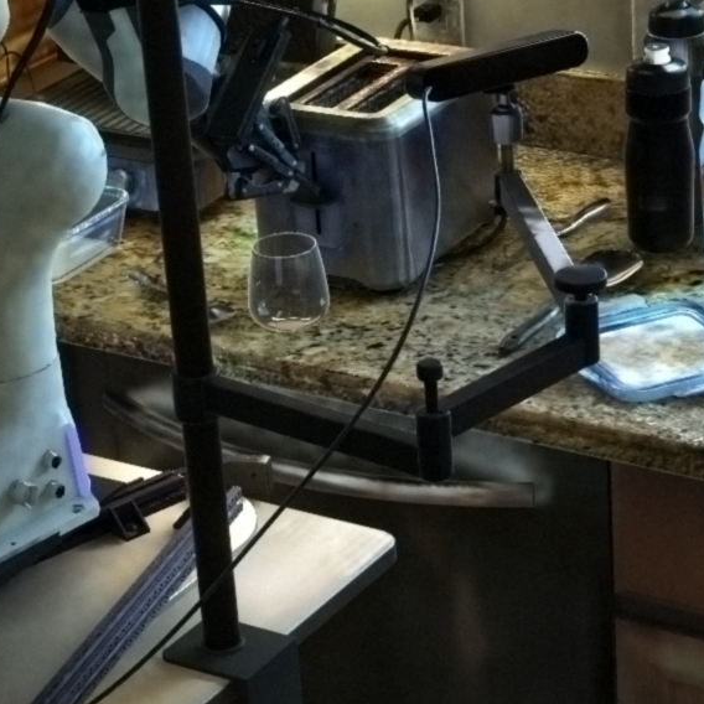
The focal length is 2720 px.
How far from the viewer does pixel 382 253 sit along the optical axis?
9.262ft

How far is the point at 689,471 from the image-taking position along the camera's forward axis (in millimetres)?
2498

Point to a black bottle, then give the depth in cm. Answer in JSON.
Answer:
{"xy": [668, 186], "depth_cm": 286.6}

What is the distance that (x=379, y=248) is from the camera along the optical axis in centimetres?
282.1

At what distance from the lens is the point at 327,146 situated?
9.179ft

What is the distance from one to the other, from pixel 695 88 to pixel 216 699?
1000 mm

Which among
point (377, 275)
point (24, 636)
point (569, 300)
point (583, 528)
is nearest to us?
point (569, 300)

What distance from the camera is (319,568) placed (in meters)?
2.41

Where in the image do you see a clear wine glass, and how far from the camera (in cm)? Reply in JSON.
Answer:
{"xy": [288, 260], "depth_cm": 273.9}

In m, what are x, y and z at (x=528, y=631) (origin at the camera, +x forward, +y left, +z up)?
(2.745, -0.178, -0.282)

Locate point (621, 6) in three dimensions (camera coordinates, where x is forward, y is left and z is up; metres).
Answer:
(3.110, -0.309, 0.395)

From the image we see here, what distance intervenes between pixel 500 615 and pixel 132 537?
46.9cm

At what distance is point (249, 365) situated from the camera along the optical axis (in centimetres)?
274.1

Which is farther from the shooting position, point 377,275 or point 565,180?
point 565,180

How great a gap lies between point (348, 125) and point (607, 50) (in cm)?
48.3

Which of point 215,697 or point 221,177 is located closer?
point 215,697

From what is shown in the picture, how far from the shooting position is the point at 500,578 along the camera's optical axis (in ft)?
8.99

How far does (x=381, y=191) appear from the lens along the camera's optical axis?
2.79 m

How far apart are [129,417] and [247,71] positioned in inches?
16.79
